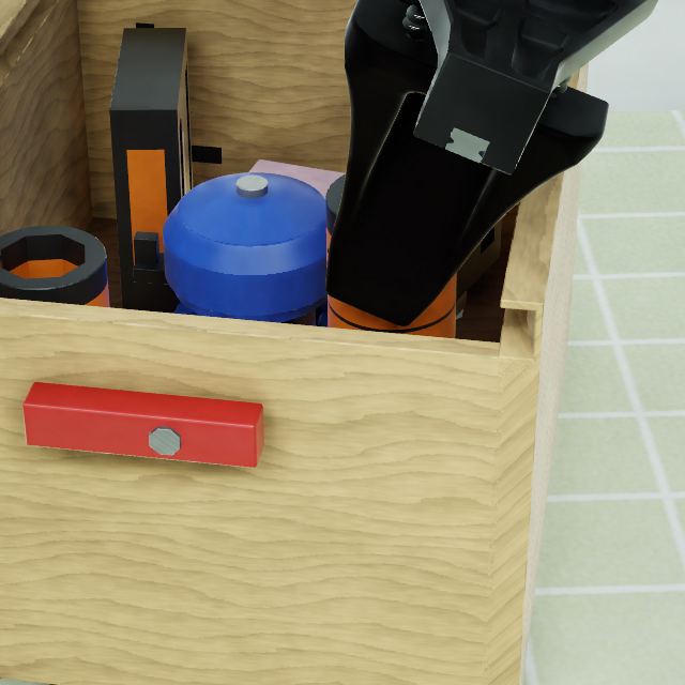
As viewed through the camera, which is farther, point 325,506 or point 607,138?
point 607,138

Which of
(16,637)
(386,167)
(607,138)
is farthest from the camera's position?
(607,138)

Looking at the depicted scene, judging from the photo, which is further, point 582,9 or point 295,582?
point 295,582

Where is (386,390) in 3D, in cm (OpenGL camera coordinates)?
(1.0, -1.0, -44.5)

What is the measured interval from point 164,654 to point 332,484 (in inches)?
2.73

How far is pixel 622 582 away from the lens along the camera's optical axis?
0.54 meters

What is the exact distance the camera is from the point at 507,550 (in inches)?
18.26

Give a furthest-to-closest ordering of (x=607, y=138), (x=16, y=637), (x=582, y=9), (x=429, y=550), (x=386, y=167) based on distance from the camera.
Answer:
(x=607, y=138) → (x=16, y=637) → (x=429, y=550) → (x=386, y=167) → (x=582, y=9)

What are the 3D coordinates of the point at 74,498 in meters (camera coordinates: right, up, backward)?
(-0.062, -0.036, -0.476)

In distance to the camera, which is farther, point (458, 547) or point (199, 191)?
point (199, 191)

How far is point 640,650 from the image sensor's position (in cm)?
52.2

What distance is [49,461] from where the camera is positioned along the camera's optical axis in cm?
47.1

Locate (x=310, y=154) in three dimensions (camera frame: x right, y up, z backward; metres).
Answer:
(-0.009, 0.056, -0.619)

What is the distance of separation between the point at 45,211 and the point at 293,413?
16.5 cm

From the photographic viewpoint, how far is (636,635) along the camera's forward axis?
52.6cm

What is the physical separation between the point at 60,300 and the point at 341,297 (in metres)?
0.07

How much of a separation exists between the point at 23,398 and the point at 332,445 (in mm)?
70

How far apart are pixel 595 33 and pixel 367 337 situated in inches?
3.44

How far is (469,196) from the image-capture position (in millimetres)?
439

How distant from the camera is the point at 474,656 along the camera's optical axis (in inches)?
18.98

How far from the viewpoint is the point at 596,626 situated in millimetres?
529

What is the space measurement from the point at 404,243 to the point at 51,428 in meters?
0.09

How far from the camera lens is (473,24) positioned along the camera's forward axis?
1.273 ft
